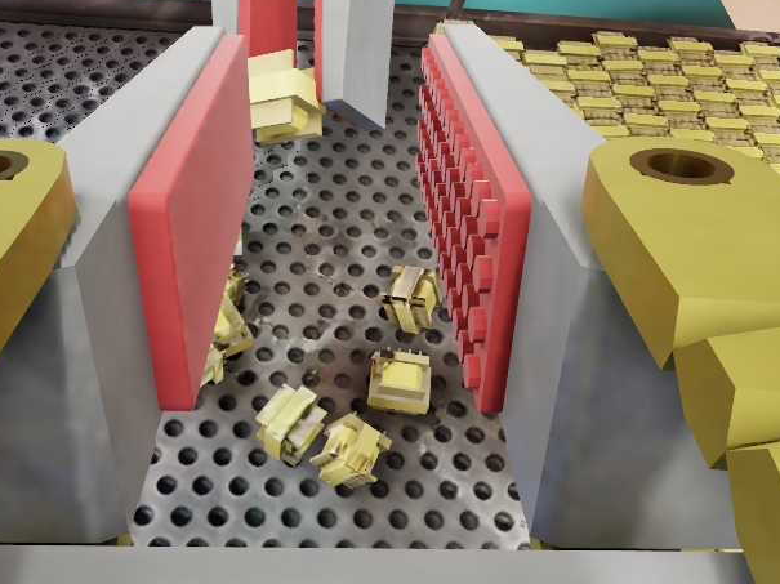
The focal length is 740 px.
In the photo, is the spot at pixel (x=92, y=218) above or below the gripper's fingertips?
below
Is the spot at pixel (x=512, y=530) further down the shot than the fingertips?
yes
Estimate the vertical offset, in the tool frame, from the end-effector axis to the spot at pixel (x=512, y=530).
13.3 centimetres down
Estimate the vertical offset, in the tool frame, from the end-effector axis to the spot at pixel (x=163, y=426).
11.4 centimetres down
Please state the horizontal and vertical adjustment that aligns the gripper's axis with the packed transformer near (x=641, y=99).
12.5 centimetres to the right; 5.8 centimetres down
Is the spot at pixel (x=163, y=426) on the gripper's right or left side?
left
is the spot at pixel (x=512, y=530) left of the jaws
no
